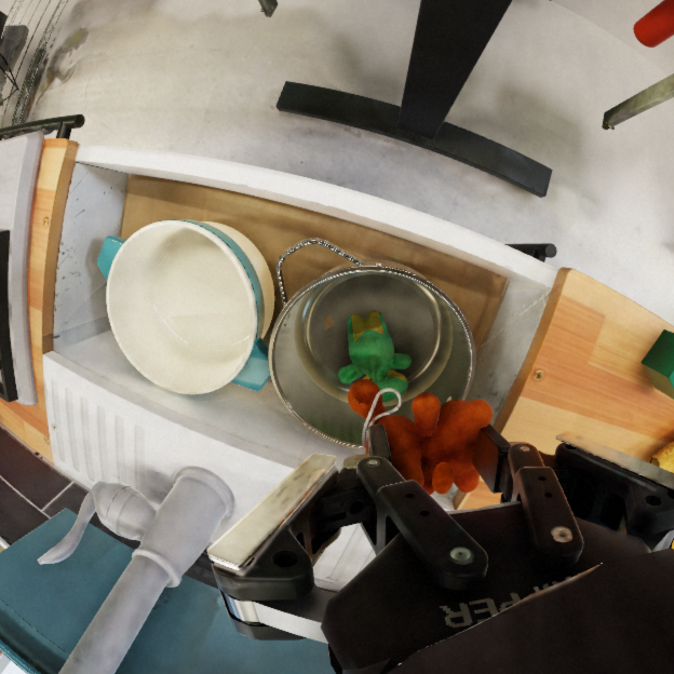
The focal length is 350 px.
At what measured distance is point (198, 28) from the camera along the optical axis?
59.9cm

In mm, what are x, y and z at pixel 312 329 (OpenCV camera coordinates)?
(-19, -6, 272)

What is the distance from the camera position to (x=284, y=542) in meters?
0.072

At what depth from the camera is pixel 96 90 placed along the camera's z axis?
0.655 m

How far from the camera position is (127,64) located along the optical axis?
2.073 feet

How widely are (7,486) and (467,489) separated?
358mm

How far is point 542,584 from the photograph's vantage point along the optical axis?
5.1 centimetres

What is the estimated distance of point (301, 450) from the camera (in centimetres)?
22.4

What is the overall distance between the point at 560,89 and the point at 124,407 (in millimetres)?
1016

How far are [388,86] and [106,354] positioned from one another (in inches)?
29.36

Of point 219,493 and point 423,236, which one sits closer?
point 423,236

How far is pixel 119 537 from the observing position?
0.666 ft

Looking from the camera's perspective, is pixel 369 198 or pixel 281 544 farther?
pixel 369 198

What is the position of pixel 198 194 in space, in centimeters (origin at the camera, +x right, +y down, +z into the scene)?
(-11.0, -11.3, 24.3)

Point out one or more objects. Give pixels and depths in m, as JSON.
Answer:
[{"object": "green plush toy", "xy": [373, 328], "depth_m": 0.246}, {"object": "orange plush toy", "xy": [429, 462], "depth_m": 0.154}, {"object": "gray faucet lever", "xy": [116, 507], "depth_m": 0.156}]

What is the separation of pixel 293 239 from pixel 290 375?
0.329 feet

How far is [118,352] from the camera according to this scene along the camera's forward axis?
25.9 cm
